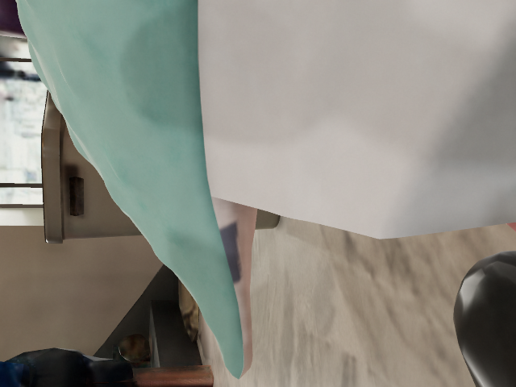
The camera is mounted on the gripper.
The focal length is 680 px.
After going 5.2 cm forward, am I still short of the surface at x=353, y=35?
No.
After going 1.6 cm forward, am I still short of the surface at x=289, y=10?
Yes.
How far is the surface at x=353, y=35 laterally from where the fingertips are? Reply in plain English.
2.5 cm to the right to line up with the surface at x=353, y=35.
Estimate how much forward motion is left before the fingertips draw even with the surface at x=389, y=137. Reply in plain English.
It's 1.6 cm.
I need to line up with the surface at x=389, y=137. How far sideways? Reply in plain English.
From here, 3.1 cm to the right.
State whether the surface at x=289, y=10 appears left or right of the gripper. Reply in plain English.
Going by the photo, right.
